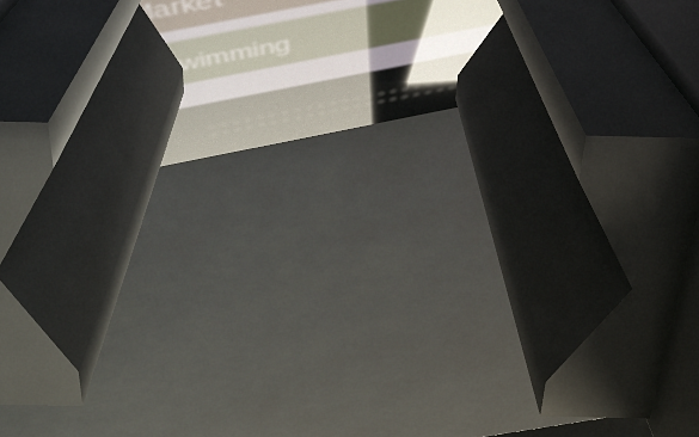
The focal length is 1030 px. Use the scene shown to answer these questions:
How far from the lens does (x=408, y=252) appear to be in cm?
29.0

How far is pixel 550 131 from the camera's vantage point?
87 mm

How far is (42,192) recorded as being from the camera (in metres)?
0.07

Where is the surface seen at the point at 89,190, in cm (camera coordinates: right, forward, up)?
(-2.1, 8.1, 0.2)

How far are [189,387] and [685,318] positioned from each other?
280 mm

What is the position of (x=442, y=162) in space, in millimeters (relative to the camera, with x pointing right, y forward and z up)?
(23, 257, 14)

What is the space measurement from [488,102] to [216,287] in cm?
18.7

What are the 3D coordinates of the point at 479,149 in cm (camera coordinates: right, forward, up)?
(1.3, 10.0, 0.7)

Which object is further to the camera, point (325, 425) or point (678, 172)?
point (325, 425)

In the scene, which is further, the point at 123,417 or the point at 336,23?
the point at 123,417

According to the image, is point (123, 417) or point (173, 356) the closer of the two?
point (173, 356)

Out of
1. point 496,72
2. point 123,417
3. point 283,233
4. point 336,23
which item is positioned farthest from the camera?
point 123,417

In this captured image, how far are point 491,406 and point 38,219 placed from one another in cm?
35.2

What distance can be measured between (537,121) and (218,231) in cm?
17.6

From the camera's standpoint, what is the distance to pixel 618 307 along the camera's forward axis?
0.07 metres

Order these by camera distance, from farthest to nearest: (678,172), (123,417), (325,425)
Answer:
1. (325,425)
2. (123,417)
3. (678,172)

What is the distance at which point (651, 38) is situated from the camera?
7.2cm

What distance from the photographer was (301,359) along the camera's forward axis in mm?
333

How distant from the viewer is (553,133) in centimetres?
8.7

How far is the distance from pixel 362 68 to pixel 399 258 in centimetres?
9.3

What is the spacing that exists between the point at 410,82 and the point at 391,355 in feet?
0.49

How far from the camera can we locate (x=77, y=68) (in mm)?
66

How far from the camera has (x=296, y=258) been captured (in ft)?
0.92
